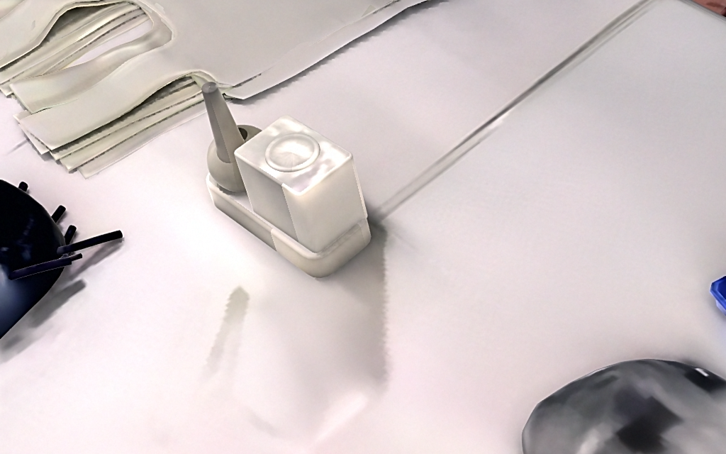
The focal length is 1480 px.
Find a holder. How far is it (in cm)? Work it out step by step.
Position in the image: (278, 164)
Edges: (210, 126), (368, 242)
Apparent span = √((368 - 210)² + (242 - 126)²) = 196 px
Actual span ≈ 23.7 cm
Depth = focal length × actual span / apparent span = 1480 × 23.7 / 196 = 179.0 cm
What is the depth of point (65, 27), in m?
2.17
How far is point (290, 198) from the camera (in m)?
1.71
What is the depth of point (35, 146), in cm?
200.8
